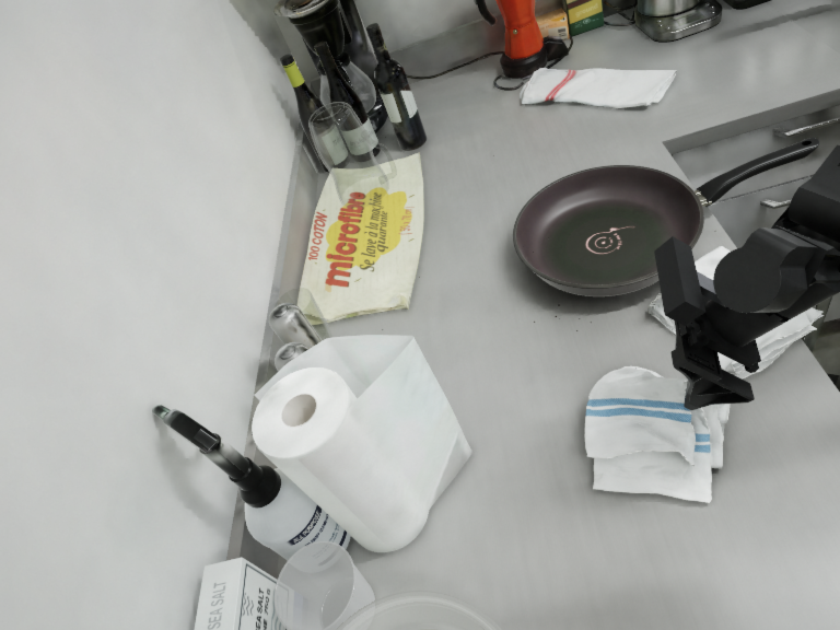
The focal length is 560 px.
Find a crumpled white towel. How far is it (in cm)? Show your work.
Position in the image: (658, 447)
Opposite edges: (647, 493), (661, 376)
Size in pixels = √((661 − 647)² + (493 − 376)²) = 118 px
Actual size ≈ 14.7 cm
Depth = focal length × actual size ÷ size in pixels = 560 × 14.7 ÷ 118 = 69.8 cm
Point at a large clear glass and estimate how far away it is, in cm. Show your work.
Position in the image: (337, 130)
Opposite edges: (330, 102), (377, 201)
Size in pixels = √((377 − 330)² + (201 − 102)²) = 110 px
Actual size ≈ 23.6 cm
Depth = focal length × actual size ÷ size in pixels = 560 × 23.6 ÷ 110 = 120.1 cm
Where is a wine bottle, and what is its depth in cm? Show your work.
Position in the image: (404, 125)
Opposite edges: (372, 24), (414, 149)
Size in pixels = √((414 − 372)² + (149 − 24)²) = 132 px
Actual size ≈ 30.2 cm
Depth = focal length × actual size ÷ size in pixels = 560 × 30.2 ÷ 132 = 128.1 cm
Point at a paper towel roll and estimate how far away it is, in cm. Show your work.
Position in the image: (359, 455)
Opposite edges: (307, 495), (428, 365)
Size in pixels = √((428 − 307)² + (495 − 365)²) = 178 px
Actual size ≈ 19.9 cm
Depth = focal length × actual size ÷ size in pixels = 560 × 19.9 ÷ 178 = 62.6 cm
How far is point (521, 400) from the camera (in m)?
0.850
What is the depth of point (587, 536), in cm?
69.5
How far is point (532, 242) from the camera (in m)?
1.046
